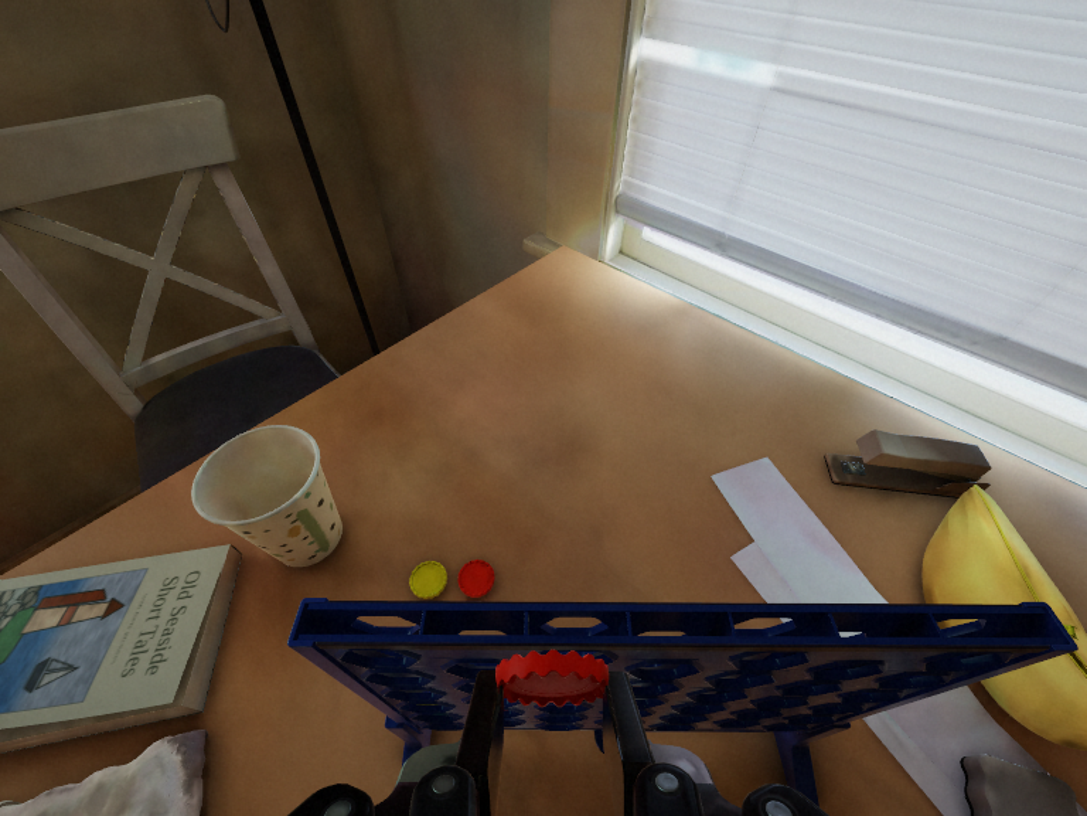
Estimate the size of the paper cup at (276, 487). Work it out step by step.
Real size ≈ 12.1 cm
Edges: (213, 451), (342, 524)
Apparent size = √((342 − 213)² + (524 − 451)²) = 148 px
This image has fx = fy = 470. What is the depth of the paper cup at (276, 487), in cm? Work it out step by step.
Depth = focal length × real size ÷ apparent size = 470 × 12.1 ÷ 148 = 38.4 cm
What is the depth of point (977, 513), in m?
0.403
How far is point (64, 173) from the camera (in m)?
0.718
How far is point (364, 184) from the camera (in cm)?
118.1
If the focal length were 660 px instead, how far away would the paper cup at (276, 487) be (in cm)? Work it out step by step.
Depth = focal length × real size ÷ apparent size = 660 × 12.1 ÷ 148 = 54.0 cm
